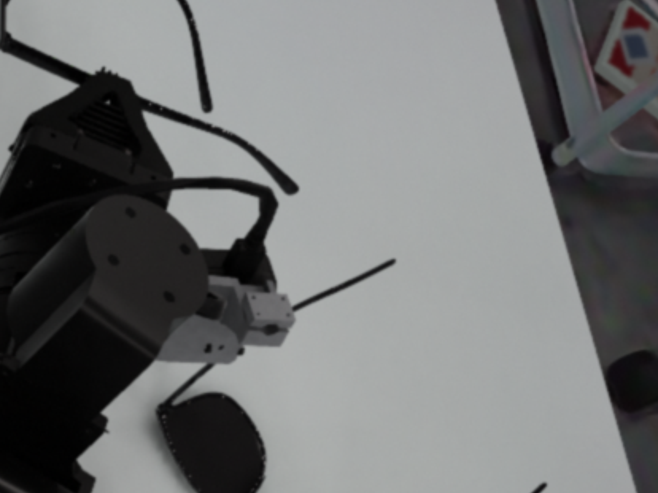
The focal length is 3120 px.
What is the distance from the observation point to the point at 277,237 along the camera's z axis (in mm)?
1704

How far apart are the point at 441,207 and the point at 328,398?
160mm

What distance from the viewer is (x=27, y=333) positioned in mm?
1206

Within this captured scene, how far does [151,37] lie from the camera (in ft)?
5.622

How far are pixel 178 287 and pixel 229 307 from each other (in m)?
0.122

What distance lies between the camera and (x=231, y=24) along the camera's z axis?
175.0cm

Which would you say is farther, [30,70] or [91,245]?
[30,70]

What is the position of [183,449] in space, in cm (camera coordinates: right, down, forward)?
(-7.5, 10.4, 160.4)

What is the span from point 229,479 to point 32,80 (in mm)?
237

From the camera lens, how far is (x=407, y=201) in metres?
1.769

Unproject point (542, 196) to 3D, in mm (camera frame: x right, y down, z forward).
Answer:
(125, -29, 1829)

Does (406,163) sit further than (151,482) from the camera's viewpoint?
Yes

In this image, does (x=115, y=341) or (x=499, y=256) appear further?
(x=499, y=256)

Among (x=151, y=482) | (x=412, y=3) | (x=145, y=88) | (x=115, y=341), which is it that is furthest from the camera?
(x=412, y=3)

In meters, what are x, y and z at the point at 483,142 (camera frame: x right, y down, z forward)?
(0.090, -0.061, 1.821)

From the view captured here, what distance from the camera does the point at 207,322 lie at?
1.330 metres

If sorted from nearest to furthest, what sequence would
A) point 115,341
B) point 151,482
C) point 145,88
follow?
point 115,341
point 151,482
point 145,88

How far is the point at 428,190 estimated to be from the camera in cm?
178.1

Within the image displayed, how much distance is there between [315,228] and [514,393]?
0.148m

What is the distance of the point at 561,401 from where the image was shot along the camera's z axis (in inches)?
69.71

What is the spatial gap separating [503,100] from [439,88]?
0.046 meters

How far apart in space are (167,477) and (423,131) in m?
0.305

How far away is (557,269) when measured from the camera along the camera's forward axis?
1.811 m
